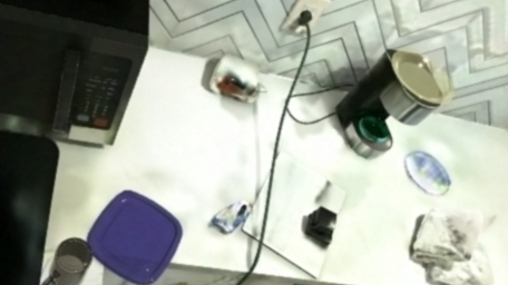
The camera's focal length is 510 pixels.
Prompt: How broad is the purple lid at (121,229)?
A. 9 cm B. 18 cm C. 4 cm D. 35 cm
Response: B. 18 cm

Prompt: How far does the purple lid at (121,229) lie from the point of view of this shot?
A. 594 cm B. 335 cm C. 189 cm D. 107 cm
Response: D. 107 cm

